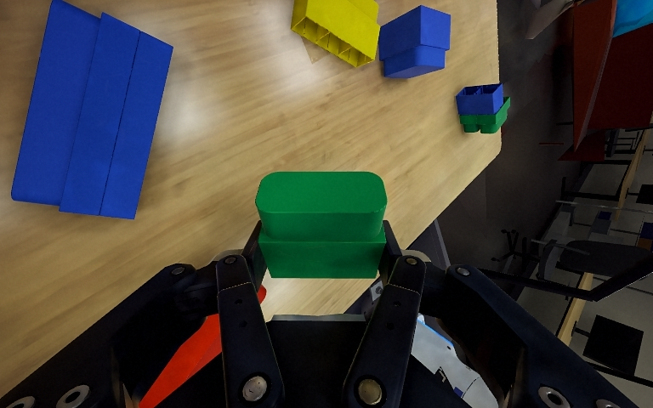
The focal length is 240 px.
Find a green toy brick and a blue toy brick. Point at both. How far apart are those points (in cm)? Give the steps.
Green toy brick: pixel (301, 217), depth ~ 10.5 cm
Blue toy brick: pixel (123, 175), depth ~ 16.6 cm
Offset across the image ~ 13.1 cm
Depth offset = 16.6 - 10.5 = 6.1 cm
Total distance = sqrt(offset across the image**2 + depth offset**2) = sqrt(13.1**2 + 6.1**2) = 14.5 cm
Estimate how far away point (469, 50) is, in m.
0.449
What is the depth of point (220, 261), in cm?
10.0
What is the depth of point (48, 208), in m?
0.169
